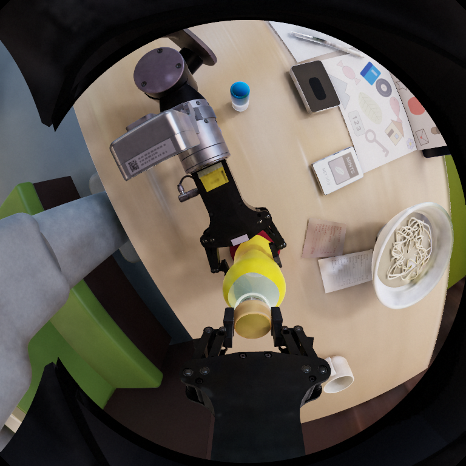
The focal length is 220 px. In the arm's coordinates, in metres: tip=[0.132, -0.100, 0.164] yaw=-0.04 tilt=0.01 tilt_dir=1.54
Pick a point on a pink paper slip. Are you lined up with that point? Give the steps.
Pink paper slip: at (323, 243)
Spot straight below the gripper: (248, 238)
Offset right in the image ≈ 0.141 m
Offset up in the image ≈ -0.021 m
Image right, in the arm's axes = (cos(yaw), sin(yaw)) = (cos(-0.04), sin(-0.04)) = (0.999, -0.040)
Image up, in the arm's axes = (-sin(yaw), cos(yaw)) = (0.040, 0.999)
Move = offset right · image right + offset up · image up = 0.141 · (0.999, -0.040) + (-0.021) · (0.040, 0.999) = (0.140, -0.027) m
New position = tip + move = (0.132, -0.100) + (0.140, -0.027) = (0.272, -0.127) m
Distance to move = √(0.140² + (-0.027)²) = 0.143 m
Lined up (within 0.02 m)? 0.143 ≥ 0.02, so no
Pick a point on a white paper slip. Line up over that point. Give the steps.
White paper slip: at (344, 273)
Spot straight below the gripper: (248, 238)
Offset right in the image ≈ 0.200 m
Offset up in the image ≈ -0.089 m
Image right, in the arm's axes = (cos(yaw), sin(yaw)) = (cos(-0.04), sin(-0.04)) = (0.999, -0.040)
Image up, in the arm's axes = (-sin(yaw), cos(yaw)) = (0.040, 0.999)
Move = offset right · image right + offset up · image up = 0.200 · (0.999, -0.040) + (-0.089) · (0.040, 0.999) = (0.196, -0.097) m
New position = tip + move = (0.132, -0.100) + (0.196, -0.097) = (0.328, -0.197) m
Distance to move = √(0.196² + (-0.097)²) = 0.219 m
Lined up to begin with (within 0.02 m)? 0.219 ≥ 0.02, so no
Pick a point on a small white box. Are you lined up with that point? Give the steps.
Small white box: at (344, 168)
Spot straight below the gripper: (248, 238)
Offset right in the image ≈ 0.168 m
Offset up in the image ≈ 0.118 m
Image right, in the arm's axes = (cos(yaw), sin(yaw)) = (cos(-0.04), sin(-0.04)) = (0.999, -0.040)
Image up, in the arm's axes = (-sin(yaw), cos(yaw)) = (0.040, 0.999)
Move = offset right · image right + offset up · image up = 0.168 · (0.999, -0.040) + 0.118 · (0.040, 0.999) = (0.173, 0.111) m
New position = tip + move = (0.132, -0.100) + (0.173, 0.111) = (0.305, 0.011) m
Distance to move = √(0.173² + 0.111²) = 0.206 m
Lined up (within 0.02 m)? 0.206 ≥ 0.02, so no
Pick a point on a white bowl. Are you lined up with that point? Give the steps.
White bowl: at (400, 277)
Spot straight below the gripper: (248, 238)
Offset right in the image ≈ 0.303 m
Offset up in the image ≈ -0.075 m
Image right, in the arm's axes = (cos(yaw), sin(yaw)) = (cos(-0.04), sin(-0.04)) = (0.999, -0.040)
Image up, in the arm's axes = (-sin(yaw), cos(yaw)) = (0.040, 0.999)
Move = offset right · image right + offset up · image up = 0.303 · (0.999, -0.040) + (-0.075) · (0.040, 0.999) = (0.300, -0.087) m
New position = tip + move = (0.132, -0.100) + (0.300, -0.087) = (0.432, -0.187) m
Distance to move = √(0.300² + (-0.087)²) = 0.312 m
Lined up (within 0.02 m)? 0.312 ≥ 0.02, so no
